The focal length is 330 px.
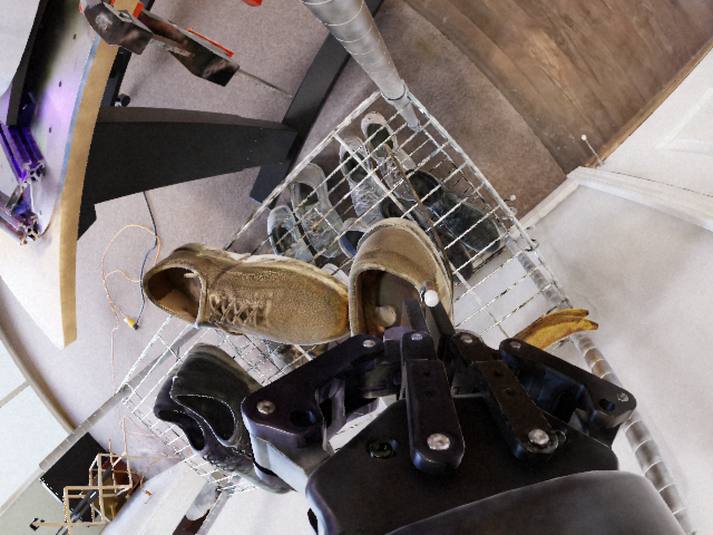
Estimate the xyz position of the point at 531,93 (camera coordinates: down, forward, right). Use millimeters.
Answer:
(-485, 756, 488)

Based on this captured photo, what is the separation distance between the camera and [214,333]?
1.267 metres

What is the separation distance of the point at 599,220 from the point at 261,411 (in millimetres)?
722

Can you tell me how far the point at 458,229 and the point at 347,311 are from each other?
1.435ft

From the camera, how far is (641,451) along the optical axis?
175 millimetres

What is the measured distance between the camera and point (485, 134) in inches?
32.36

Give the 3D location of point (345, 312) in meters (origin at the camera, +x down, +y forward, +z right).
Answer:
(0.051, 0.377, -0.012)

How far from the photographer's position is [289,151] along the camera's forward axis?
830 mm

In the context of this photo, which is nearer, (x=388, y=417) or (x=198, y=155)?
(x=388, y=417)

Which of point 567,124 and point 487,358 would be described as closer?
point 487,358

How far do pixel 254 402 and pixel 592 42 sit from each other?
3.754 feet

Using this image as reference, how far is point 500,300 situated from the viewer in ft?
2.193

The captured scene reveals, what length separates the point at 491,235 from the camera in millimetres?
720

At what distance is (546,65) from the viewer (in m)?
0.715

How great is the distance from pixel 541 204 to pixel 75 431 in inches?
51.74

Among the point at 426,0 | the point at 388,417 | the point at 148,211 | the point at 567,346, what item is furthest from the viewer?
the point at 148,211

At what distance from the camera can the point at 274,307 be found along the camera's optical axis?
36.2cm
